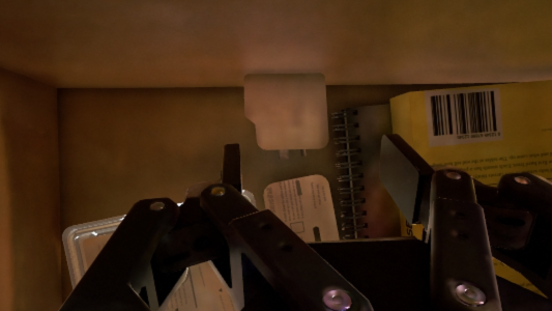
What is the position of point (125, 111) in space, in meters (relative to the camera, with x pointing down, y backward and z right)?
(-0.030, -0.259, -0.103)

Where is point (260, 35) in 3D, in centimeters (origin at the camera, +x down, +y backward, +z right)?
(-4.9, -16.0, -0.7)

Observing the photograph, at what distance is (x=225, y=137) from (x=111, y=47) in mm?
111

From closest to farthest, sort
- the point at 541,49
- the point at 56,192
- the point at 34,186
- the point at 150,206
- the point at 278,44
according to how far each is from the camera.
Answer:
the point at 150,206 < the point at 278,44 < the point at 541,49 < the point at 34,186 < the point at 56,192

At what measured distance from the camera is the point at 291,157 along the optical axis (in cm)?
26.9

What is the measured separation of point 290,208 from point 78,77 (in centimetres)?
15.2

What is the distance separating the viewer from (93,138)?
257 mm

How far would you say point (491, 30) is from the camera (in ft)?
0.54

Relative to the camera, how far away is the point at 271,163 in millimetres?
268

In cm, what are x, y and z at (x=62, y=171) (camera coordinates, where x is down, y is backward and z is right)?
(1.1, -25.6, -14.5)

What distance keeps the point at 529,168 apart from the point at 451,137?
52 mm

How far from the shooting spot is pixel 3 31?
0.14 metres

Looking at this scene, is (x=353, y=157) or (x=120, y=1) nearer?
(x=120, y=1)

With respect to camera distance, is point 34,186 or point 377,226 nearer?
point 34,186

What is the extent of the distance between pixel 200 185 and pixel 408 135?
0.15 metres

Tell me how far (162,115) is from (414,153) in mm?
176

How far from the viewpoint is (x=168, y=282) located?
0.12 meters

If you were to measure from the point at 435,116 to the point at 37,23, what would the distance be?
0.21 metres

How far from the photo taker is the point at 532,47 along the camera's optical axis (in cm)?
19.4

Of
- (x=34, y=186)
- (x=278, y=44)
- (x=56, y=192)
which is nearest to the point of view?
(x=278, y=44)

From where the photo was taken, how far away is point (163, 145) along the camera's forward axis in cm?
26.1

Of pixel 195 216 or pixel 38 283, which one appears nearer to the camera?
pixel 195 216

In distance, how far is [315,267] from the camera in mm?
81
